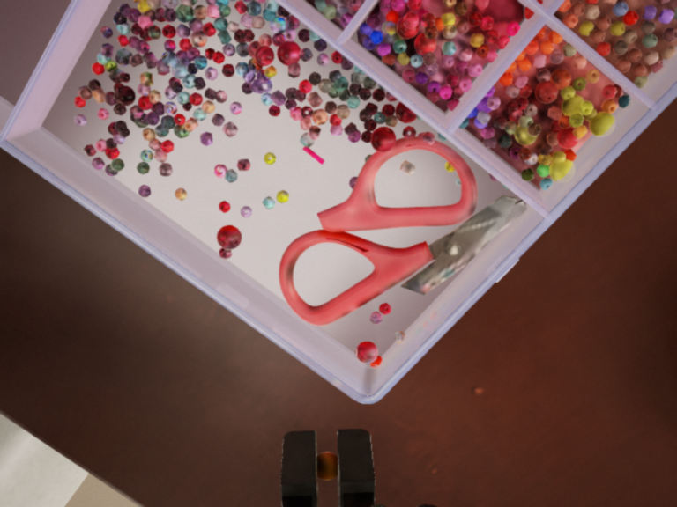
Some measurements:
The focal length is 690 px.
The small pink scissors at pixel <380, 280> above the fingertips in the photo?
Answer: Yes.
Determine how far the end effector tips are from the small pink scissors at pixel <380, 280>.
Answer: Straight-line range from the fingertips to the small pink scissors at pixel <380, 280>: 4.6 cm.
